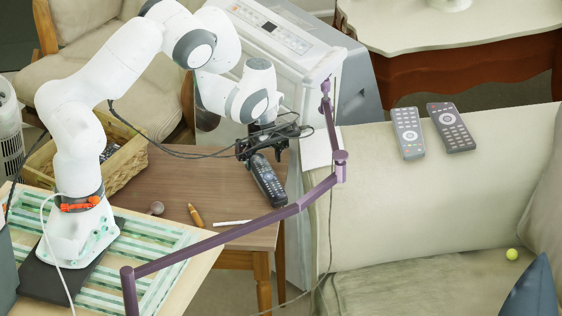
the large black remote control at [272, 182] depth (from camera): 448 centimetres
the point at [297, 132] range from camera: 433 centimetres
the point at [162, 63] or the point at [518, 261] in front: the point at [518, 261]
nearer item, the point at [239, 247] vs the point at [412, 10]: the point at [239, 247]
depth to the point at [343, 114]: 467 centimetres
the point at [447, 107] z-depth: 449 centimetres
